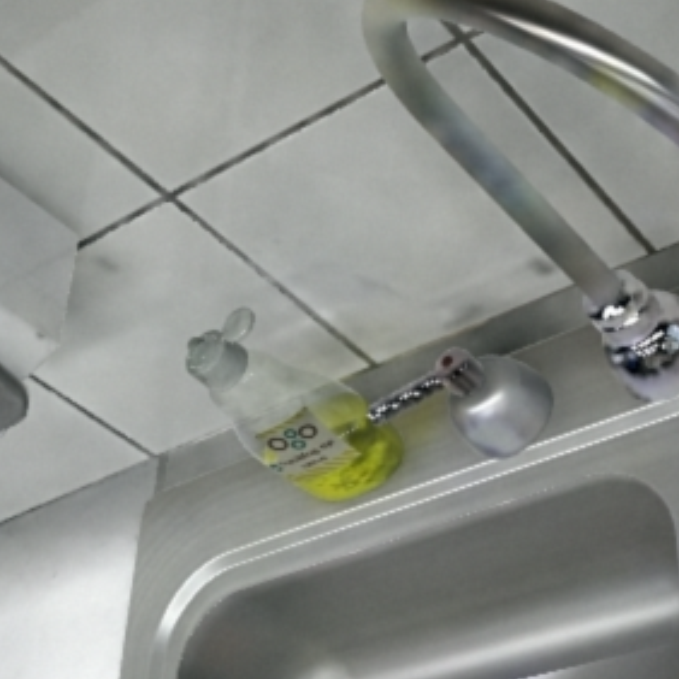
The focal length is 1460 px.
please estimate depth for the surface at (564, 535)
A rough figure will do. -> Estimated at 87cm.
Not the pixel distance, the real one: how far is the faucet handle @ (461, 381) from the surface at (538, 364)? A rough figure will do. -> I'd say 7cm.
Does the dish soap bottle @ (340, 465) fall at a range of less than 40cm from the camera? Answer yes or no. -> no
closer to camera: the surface at (473, 3) or the faucet handle @ (461, 381)? -> Pretty sure it's the surface at (473, 3).
